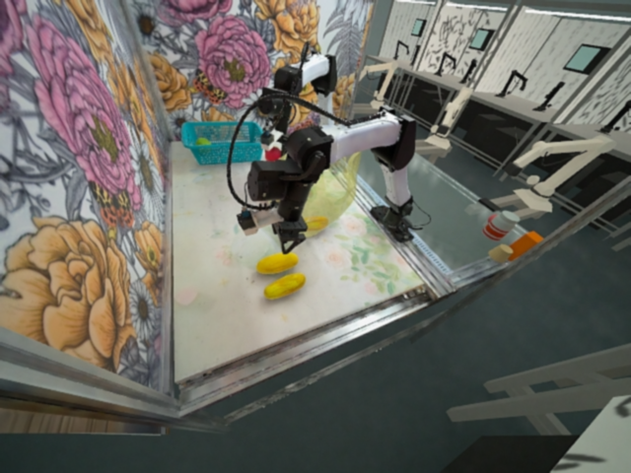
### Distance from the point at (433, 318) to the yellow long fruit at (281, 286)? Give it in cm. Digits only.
112.7

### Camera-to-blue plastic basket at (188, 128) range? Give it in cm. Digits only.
101.5

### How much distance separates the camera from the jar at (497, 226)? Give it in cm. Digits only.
83.8

